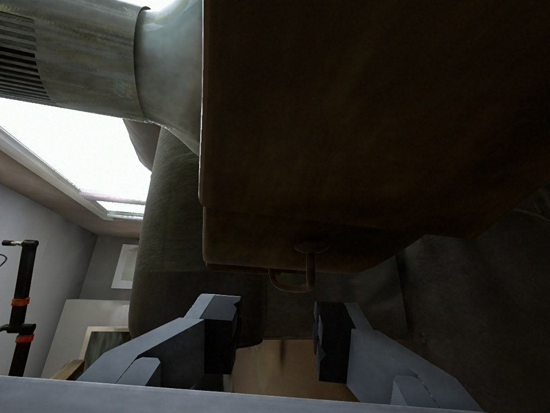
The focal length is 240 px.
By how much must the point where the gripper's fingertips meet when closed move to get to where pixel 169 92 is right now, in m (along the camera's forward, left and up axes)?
(0.207, 0.133, 0.182)

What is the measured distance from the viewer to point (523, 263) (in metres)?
0.413

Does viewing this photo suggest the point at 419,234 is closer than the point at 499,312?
Yes

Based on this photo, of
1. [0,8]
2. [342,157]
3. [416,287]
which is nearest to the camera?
[342,157]

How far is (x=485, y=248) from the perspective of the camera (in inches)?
18.67

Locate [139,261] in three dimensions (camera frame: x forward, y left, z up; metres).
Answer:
(0.438, 0.252, -0.101)

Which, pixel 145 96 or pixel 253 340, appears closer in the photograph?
pixel 145 96

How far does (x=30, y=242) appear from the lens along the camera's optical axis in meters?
0.674

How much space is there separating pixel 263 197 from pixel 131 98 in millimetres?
330

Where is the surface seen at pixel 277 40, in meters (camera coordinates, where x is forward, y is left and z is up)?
(0.040, -0.001, 0.028)

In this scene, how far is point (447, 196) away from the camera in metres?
0.076

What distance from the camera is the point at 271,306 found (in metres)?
0.548

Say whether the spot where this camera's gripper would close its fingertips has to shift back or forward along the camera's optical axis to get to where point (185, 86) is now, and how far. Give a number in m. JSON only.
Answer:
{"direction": "forward", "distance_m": 0.194}

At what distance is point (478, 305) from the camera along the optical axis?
472 millimetres

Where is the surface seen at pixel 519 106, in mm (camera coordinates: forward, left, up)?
(52, -54, 22)

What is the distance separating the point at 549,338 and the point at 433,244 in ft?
0.808

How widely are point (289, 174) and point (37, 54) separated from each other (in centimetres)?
36.7

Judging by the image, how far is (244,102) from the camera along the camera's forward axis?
0.162 feet

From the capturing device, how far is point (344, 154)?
6.1 centimetres

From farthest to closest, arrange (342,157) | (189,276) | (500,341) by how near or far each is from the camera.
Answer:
(500,341), (189,276), (342,157)

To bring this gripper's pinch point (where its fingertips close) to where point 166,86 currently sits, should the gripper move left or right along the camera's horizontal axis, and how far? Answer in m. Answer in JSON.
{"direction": "left", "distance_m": 0.135}

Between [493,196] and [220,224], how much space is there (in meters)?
0.100

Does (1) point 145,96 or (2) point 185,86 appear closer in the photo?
(2) point 185,86

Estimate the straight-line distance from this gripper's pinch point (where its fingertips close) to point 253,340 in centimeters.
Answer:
40.3

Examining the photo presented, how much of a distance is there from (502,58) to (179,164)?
48.4 cm

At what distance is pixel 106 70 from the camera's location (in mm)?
279
